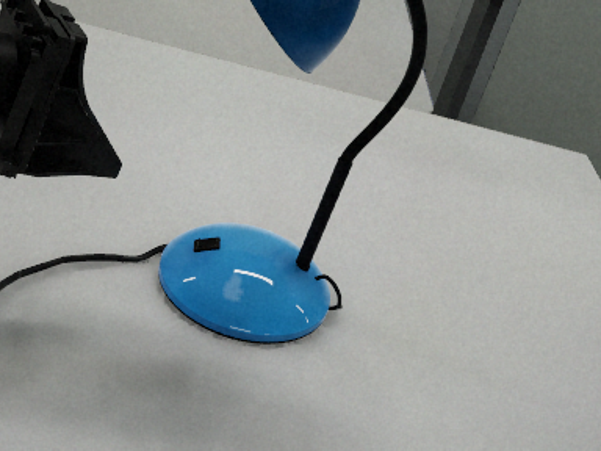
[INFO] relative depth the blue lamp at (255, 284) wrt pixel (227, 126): -302 millimetres.
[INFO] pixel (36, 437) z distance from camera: 605 millimetres.
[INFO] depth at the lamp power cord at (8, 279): 700 millimetres.
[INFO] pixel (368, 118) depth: 1180 millimetres.
